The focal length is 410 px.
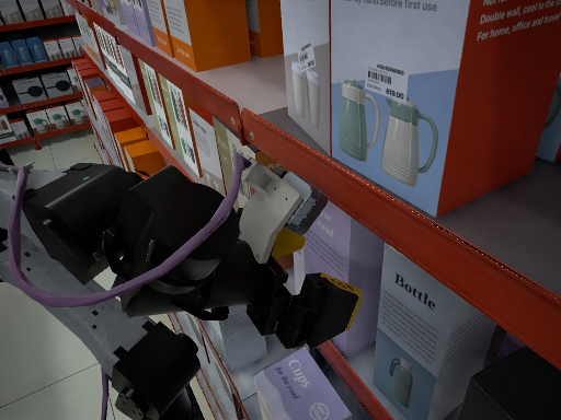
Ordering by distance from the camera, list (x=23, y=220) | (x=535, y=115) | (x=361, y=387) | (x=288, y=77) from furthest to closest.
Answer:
(x=361, y=387)
(x=288, y=77)
(x=535, y=115)
(x=23, y=220)

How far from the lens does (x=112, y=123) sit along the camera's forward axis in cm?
169.1

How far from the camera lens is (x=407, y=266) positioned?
16.02 inches

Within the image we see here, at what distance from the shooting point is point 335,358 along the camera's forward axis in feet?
1.970

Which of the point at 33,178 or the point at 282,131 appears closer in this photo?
the point at 33,178

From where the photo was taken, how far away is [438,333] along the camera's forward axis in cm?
40.4

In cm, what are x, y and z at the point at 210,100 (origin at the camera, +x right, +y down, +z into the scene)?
(-11.1, -17.5, 65.3)

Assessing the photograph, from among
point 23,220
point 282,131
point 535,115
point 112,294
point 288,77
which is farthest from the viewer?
point 288,77

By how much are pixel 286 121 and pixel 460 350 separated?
0.341 meters

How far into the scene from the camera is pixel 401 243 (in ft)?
1.134

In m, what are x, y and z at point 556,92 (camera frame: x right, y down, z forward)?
(0.256, -0.109, 0.381)

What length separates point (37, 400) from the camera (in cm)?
179.1

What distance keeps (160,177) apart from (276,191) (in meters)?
0.111

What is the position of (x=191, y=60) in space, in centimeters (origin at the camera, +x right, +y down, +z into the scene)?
(-17.0, -28.5, 78.1)

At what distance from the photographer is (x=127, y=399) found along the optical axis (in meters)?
0.417

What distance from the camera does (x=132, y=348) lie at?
42.8cm

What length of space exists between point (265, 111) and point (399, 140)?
0.276m

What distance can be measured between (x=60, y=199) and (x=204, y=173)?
0.691 m

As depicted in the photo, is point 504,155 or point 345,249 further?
point 345,249

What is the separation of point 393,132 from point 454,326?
196mm

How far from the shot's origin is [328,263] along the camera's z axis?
53.5 centimetres

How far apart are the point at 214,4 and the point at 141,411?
0.655 metres

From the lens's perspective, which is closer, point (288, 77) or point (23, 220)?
point (23, 220)
